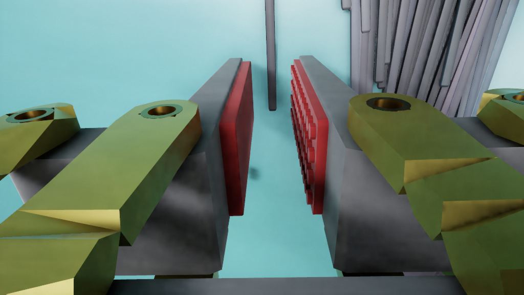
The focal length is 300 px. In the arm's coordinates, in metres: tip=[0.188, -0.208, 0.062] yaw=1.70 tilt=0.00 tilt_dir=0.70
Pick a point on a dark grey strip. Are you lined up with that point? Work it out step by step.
Dark grey strip: at (269, 9)
Where the gripper would land: (271, 80)
Error right in the image ≈ 0.000 m
Error up in the image ≈ 0.026 m
Image right, in the arm's axes = (cos(yaw), sin(yaw)) = (cos(1.70), sin(1.70)) = (-0.129, 0.992)
Image up, in the arm's axes = (-sin(yaw), cos(yaw)) = (-0.992, -0.129)
Move = error right × image right + error up × image up = 0.000 × (-0.129, 0.992) + 0.026 × (-0.992, -0.129) = (-0.026, -0.003) m
New position = tip + move = (0.188, -0.208) + (-0.026, -0.003) = (0.162, -0.211) m
Length of the move = √((-0.026)² + (-0.003)²) = 0.026 m
Lined up (within 0.02 m)? 0.026 ≥ 0.02, so no
